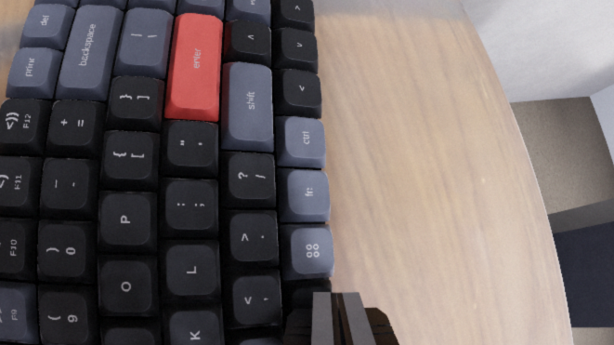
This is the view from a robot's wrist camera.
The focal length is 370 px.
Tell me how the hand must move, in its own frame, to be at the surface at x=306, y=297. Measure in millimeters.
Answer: left: 9 mm, up: 5 mm, forward: 14 mm
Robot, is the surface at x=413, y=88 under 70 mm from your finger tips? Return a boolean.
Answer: false
